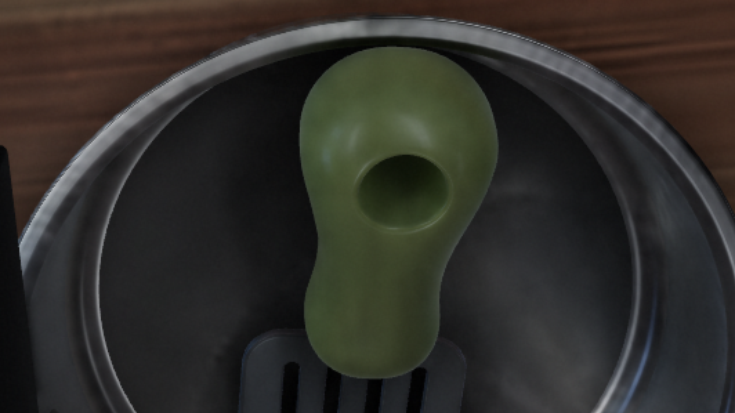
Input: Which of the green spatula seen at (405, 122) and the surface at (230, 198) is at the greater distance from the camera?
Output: The surface at (230, 198)
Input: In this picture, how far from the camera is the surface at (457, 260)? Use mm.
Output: 182 mm
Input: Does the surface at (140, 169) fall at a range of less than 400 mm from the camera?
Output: Yes
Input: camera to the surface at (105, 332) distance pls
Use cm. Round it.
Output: 18 cm
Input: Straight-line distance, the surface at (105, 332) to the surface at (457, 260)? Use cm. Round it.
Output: 5 cm
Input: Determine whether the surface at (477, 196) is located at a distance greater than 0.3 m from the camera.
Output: No
